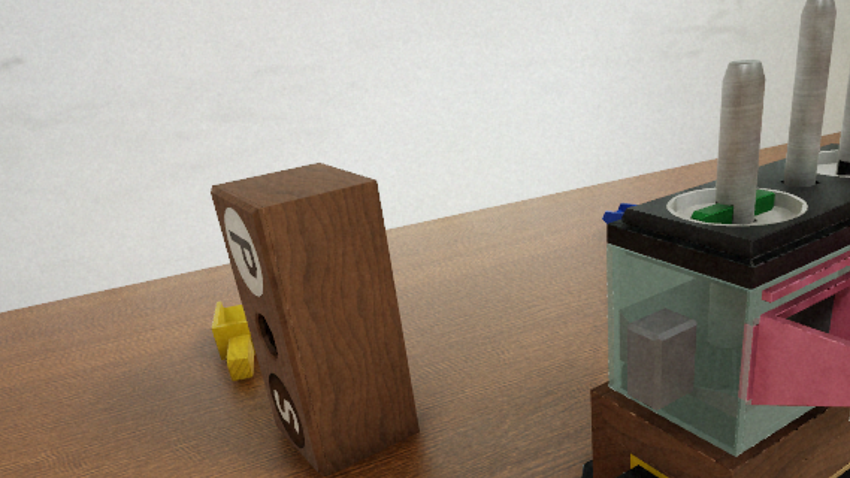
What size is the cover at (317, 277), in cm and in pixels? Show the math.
Actual span ~ 13.4 cm
Endpoints: (288, 168), (367, 457)
Span in the image = sqrt((367 - 288)**2 + (457 - 168)**2) = 300 px
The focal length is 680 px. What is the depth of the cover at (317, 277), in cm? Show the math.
Distance = focal length * actual span / span in the image = 680 * 13.4 / 300 = 30.4 cm
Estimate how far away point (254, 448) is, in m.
0.333
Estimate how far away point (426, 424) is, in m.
0.340
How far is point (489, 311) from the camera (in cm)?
45.6
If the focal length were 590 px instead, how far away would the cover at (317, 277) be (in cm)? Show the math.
Distance = focal length * actual span / span in the image = 590 * 13.4 / 300 = 26.4 cm
